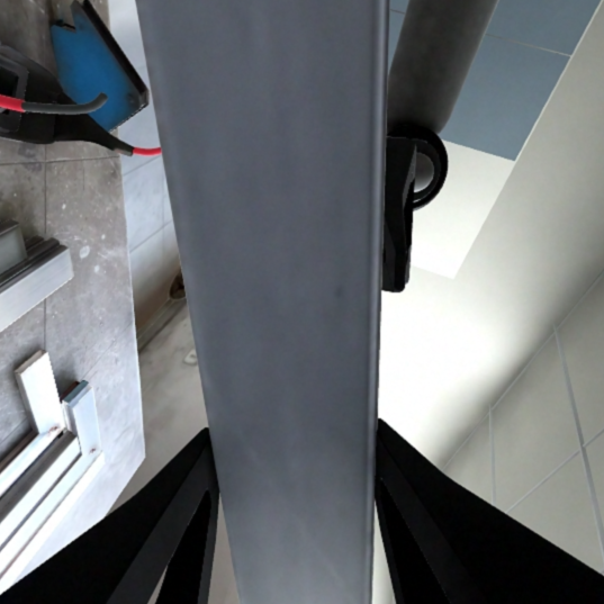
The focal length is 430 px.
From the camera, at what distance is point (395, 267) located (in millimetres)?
133

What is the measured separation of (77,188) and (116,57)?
6.19 inches

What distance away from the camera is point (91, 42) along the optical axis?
0.35m

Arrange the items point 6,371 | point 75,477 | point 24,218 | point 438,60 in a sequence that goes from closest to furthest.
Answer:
1. point 438,60
2. point 24,218
3. point 6,371
4. point 75,477

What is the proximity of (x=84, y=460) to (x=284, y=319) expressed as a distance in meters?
0.67

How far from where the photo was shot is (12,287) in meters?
0.38

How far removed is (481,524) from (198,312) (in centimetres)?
6.0

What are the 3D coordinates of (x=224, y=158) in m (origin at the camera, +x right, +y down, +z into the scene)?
(-0.013, -0.025, 0.073)

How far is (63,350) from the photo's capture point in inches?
21.23

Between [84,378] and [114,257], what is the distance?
0.18 metres

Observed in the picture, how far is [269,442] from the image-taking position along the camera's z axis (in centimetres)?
10.0

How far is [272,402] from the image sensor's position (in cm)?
9.5

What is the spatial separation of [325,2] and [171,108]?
2.9cm

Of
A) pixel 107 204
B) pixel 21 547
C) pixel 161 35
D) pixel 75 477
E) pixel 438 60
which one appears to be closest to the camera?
pixel 161 35

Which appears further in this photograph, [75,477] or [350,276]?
[75,477]

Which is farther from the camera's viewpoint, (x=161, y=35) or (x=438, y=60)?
(x=438, y=60)

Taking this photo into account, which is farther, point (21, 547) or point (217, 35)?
point (21, 547)

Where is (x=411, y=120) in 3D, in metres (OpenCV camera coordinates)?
(0.079, -0.131, 0.310)

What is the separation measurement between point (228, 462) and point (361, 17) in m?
0.09

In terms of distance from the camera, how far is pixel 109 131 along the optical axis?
0.40 m

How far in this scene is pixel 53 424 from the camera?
1.833ft

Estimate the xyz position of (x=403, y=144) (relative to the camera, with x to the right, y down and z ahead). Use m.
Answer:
(0.042, -0.066, 0.178)

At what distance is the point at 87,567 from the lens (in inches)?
2.25
